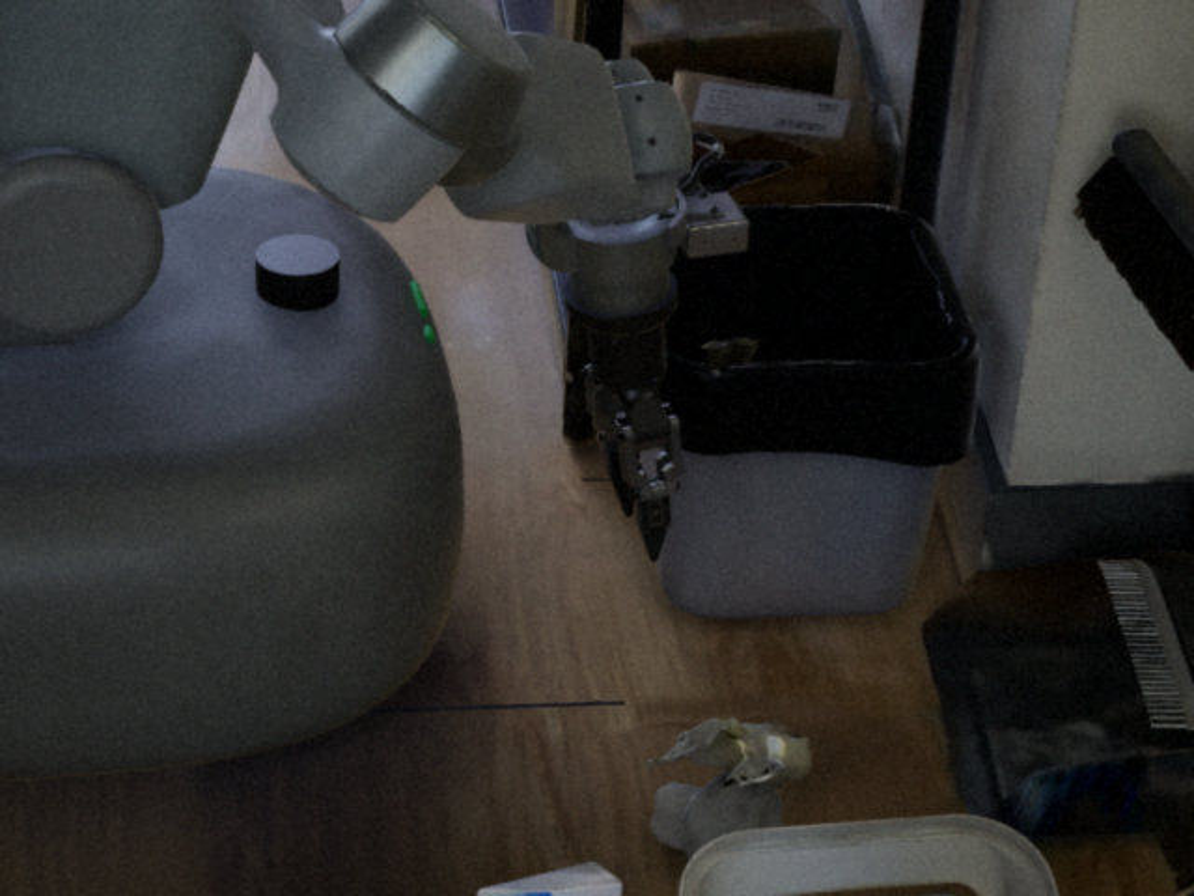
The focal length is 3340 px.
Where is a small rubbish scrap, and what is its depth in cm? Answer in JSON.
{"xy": [732, 348], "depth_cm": 257.9}
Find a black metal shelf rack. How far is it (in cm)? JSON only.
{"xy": [924, 170], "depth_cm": 263.4}
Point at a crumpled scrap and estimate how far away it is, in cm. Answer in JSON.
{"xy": [743, 792], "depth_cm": 224.8}
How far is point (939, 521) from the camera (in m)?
2.67
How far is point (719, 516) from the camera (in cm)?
247.5
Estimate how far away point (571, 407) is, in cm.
271.4
